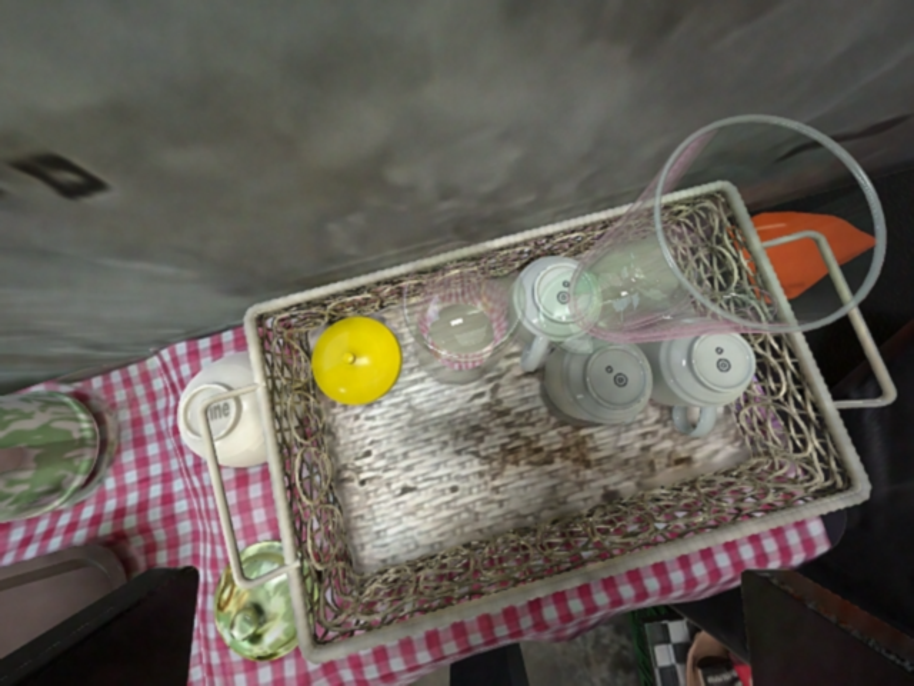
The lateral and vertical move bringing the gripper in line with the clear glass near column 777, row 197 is 12 centimeters to the right and 11 centimeters up.
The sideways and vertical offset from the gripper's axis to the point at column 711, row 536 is 17 centimeters to the right and 7 centimeters down.
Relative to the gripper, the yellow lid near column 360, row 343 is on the left.
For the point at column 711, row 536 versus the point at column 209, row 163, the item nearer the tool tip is the point at column 209, row 163.
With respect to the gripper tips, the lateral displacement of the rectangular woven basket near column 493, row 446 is 3 centimeters to the right.
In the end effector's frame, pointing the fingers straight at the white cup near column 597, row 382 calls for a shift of 11 centimeters to the right and 4 centimeters up.
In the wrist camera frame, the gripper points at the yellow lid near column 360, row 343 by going up.
